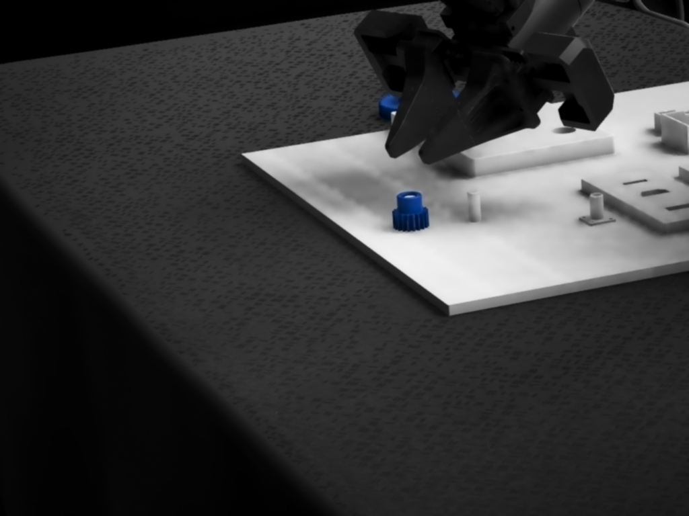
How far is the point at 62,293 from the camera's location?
5.145ft

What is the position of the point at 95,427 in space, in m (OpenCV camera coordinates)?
(-0.155, 0.106, 1.538)

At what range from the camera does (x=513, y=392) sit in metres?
1.267

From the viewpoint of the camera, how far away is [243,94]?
6.330ft

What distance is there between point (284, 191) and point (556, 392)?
1.410ft

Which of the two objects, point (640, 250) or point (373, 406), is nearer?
point (373, 406)

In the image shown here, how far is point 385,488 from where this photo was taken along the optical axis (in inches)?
45.59

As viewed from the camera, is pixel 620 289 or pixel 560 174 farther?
pixel 560 174

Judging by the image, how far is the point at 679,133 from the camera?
5.431 feet

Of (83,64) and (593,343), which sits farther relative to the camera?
(83,64)

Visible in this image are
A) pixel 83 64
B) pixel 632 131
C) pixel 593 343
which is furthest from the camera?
pixel 83 64

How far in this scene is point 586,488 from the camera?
1.140 meters

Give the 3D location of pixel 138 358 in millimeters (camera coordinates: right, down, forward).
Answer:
(-117, 57, 1404)

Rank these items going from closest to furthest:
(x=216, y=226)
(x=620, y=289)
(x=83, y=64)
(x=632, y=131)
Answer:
(x=620, y=289) → (x=216, y=226) → (x=632, y=131) → (x=83, y=64)

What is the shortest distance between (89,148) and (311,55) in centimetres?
30.1

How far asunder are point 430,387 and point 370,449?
0.286 ft

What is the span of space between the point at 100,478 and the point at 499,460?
43.4 cm

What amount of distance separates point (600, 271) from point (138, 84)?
2.150 feet

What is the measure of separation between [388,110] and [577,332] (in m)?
0.502

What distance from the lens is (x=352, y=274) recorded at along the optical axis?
1.477m

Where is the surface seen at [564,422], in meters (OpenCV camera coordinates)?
(0.109, 0.081, 1.220)

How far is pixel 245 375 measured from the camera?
1320mm

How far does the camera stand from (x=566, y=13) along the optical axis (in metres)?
1.587
